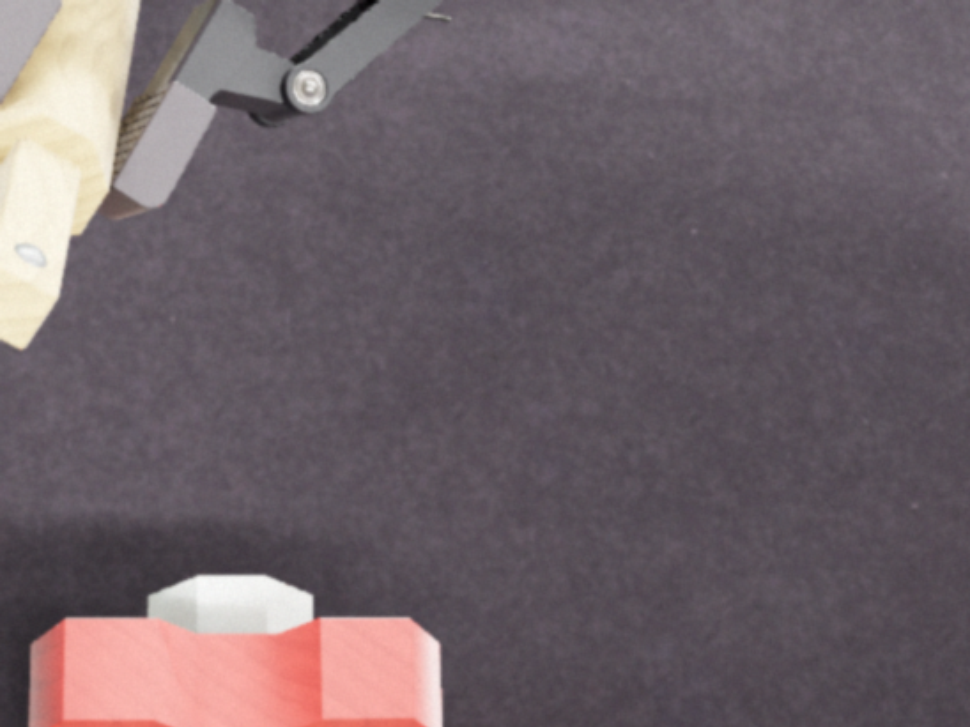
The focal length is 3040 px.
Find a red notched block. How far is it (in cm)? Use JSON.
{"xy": [300, 711], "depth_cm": 44.0}
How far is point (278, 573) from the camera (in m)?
0.538
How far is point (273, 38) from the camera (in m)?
0.590
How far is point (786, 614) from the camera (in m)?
0.547
